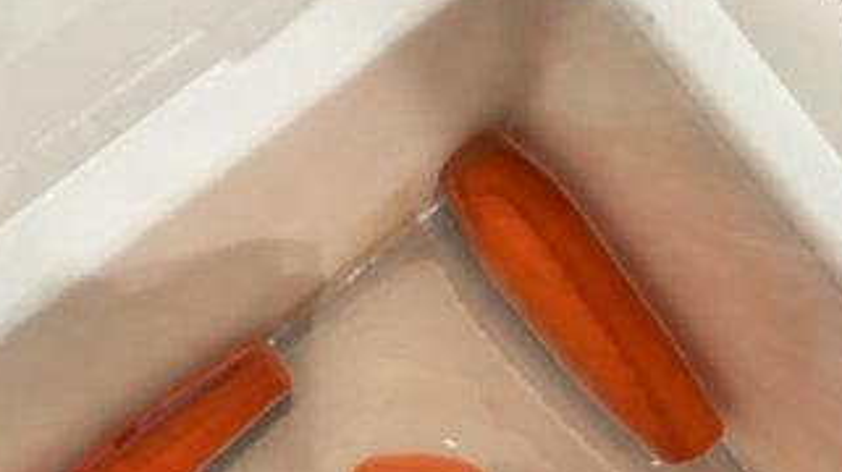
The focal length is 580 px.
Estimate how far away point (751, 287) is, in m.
0.13
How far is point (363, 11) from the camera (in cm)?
11.6
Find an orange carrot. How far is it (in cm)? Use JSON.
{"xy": [599, 302], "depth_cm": 16.9}
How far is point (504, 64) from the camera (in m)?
0.15
